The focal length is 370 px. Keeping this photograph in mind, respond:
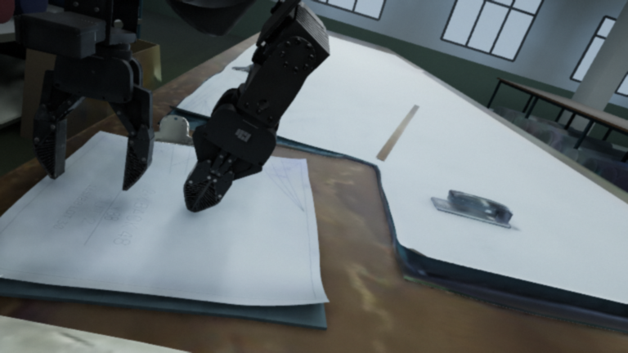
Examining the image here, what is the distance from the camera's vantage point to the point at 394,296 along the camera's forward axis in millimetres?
463

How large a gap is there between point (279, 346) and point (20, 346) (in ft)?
0.687

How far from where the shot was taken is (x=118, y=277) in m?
0.359

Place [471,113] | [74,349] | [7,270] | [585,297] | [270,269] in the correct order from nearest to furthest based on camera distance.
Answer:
[74,349]
[7,270]
[270,269]
[585,297]
[471,113]

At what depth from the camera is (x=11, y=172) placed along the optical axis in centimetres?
47.5

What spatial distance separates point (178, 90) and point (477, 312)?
84.4cm

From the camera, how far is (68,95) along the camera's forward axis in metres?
0.425

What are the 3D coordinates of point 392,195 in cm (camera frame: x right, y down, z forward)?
(15.2, 3.7, 72.1)

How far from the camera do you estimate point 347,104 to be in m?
1.341

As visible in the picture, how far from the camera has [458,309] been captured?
0.475 metres

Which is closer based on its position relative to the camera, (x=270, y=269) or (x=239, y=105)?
(x=239, y=105)

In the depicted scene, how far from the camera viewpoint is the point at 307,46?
319 millimetres

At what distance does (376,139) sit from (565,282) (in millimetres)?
565

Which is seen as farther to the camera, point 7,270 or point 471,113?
point 471,113

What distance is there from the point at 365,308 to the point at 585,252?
0.562 metres

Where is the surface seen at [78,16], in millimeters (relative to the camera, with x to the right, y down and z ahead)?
(-216, -146, 343)

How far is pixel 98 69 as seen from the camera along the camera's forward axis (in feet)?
1.313
